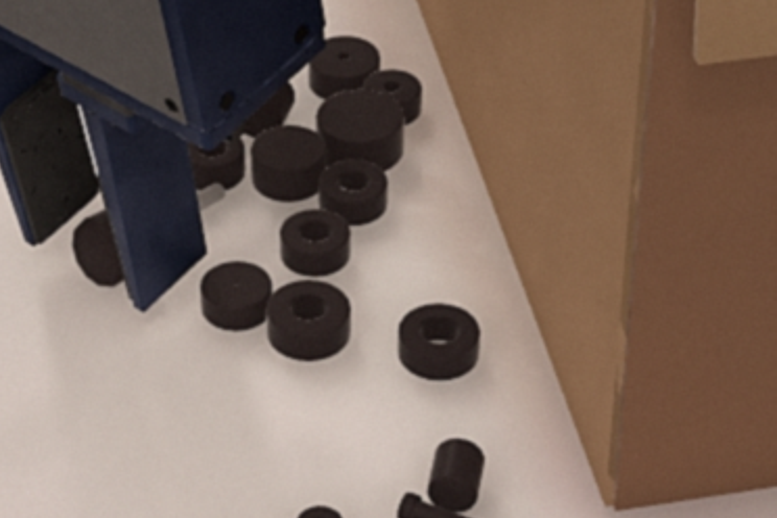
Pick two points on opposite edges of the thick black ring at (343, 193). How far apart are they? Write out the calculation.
Real size ~ 2.0 cm
Edges: (318, 193), (388, 193)
Apparent size = 388 - 318 = 70 px
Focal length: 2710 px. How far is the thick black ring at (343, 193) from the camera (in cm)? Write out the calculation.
Distance from the camera = focal length * real size / apparent size = 2710 * 2.0 / 70 = 77.4 cm
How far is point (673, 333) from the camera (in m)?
0.65
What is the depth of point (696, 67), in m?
0.60
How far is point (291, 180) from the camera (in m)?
0.78
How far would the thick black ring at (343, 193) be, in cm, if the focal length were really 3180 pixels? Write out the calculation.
Distance from the camera = focal length * real size / apparent size = 3180 * 2.0 / 70 = 90.9 cm
